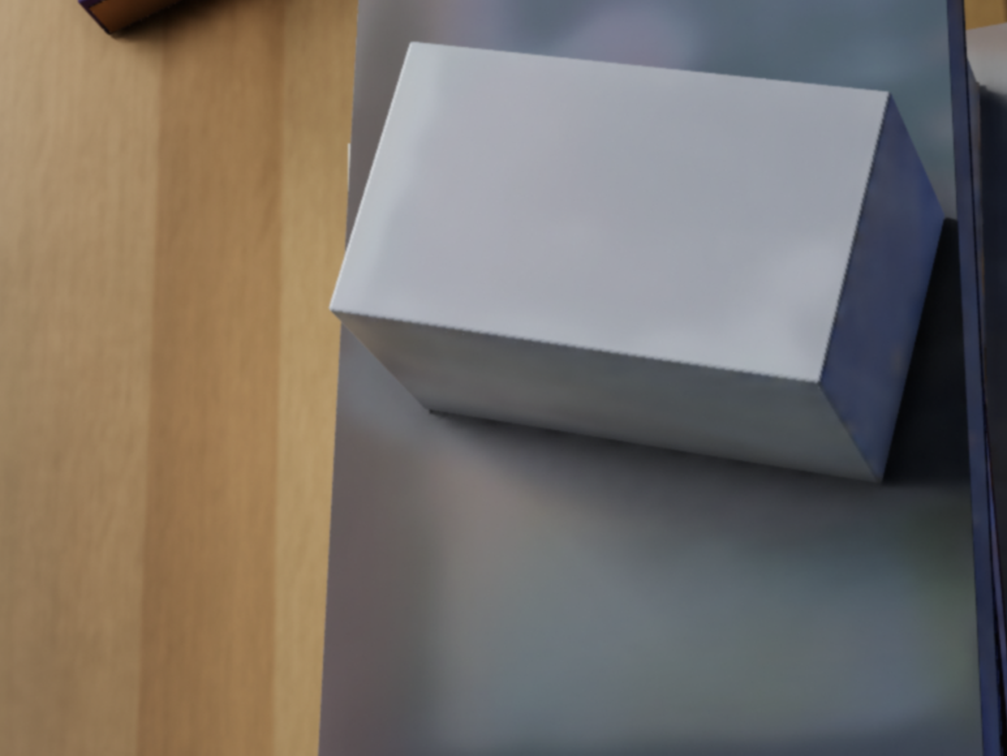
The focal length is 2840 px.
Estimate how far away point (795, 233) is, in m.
0.624
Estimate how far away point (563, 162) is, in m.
0.650
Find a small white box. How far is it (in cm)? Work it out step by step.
Pixel: (748, 200)
Endpoints: (360, 201), (926, 294)
Size in the image = √((926 − 360)² + (294 − 201)²) = 574 px
Physical size ≈ 13.4 cm
Depth = focal length × physical size / size in the image = 2840 × 13.4 / 574 = 66.3 cm
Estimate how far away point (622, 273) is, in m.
0.634
